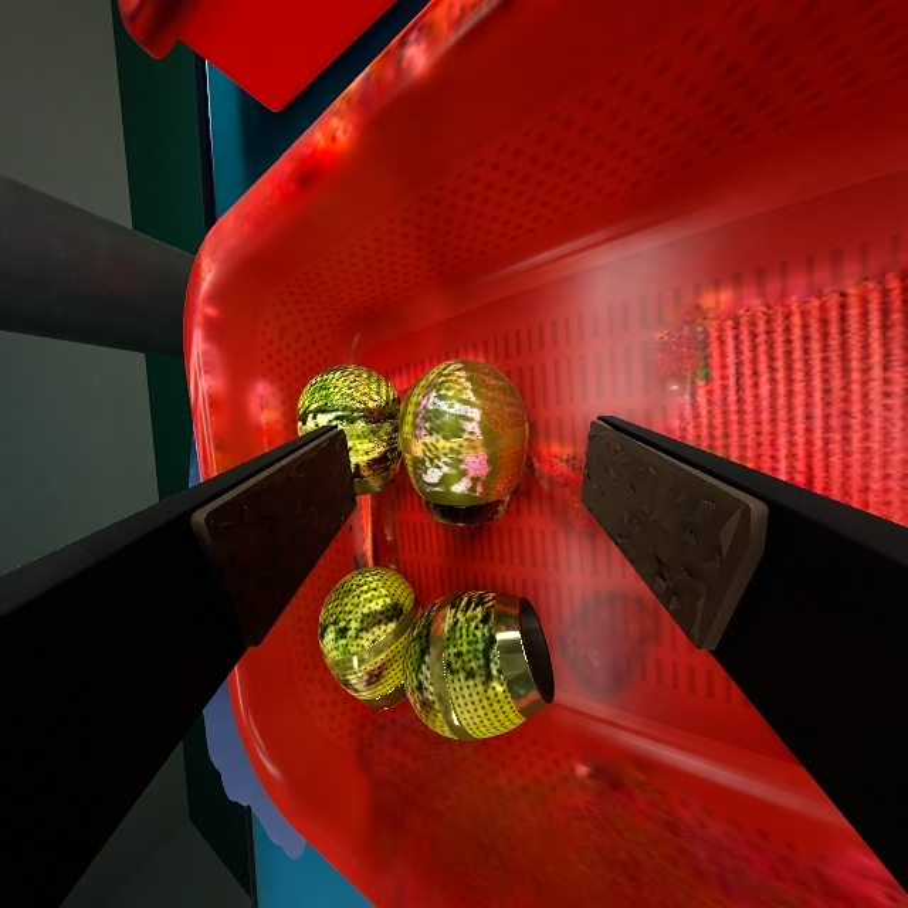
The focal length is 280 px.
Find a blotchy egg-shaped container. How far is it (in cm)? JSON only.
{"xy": [439, 436], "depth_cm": 9.6}
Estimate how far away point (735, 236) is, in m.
0.096
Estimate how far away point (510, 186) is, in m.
0.093
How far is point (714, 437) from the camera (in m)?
0.103
